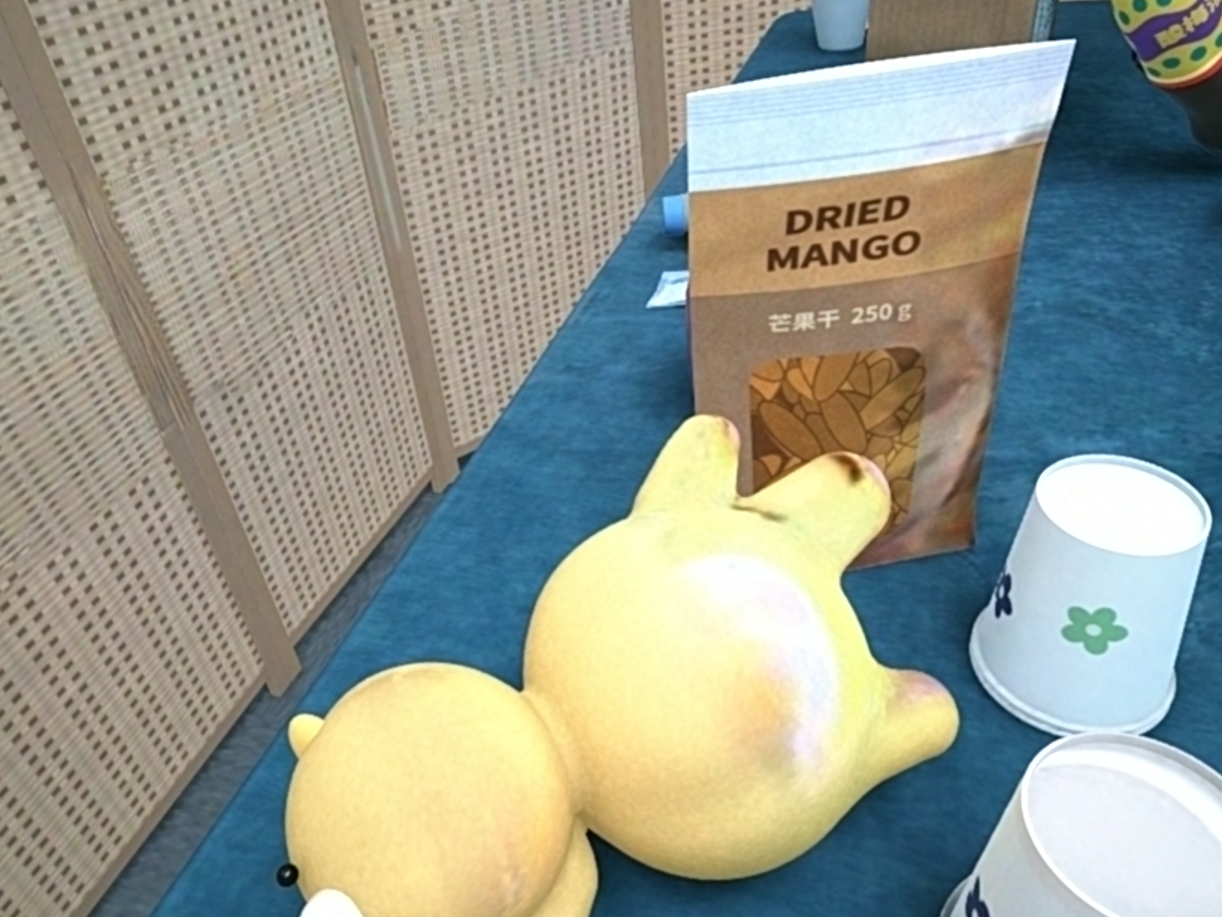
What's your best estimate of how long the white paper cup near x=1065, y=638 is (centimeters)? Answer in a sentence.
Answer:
It's 11 cm long.
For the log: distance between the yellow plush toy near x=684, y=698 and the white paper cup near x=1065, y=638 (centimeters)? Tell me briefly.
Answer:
16 cm
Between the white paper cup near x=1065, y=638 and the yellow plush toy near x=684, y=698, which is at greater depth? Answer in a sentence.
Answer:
The white paper cup sits farther back.
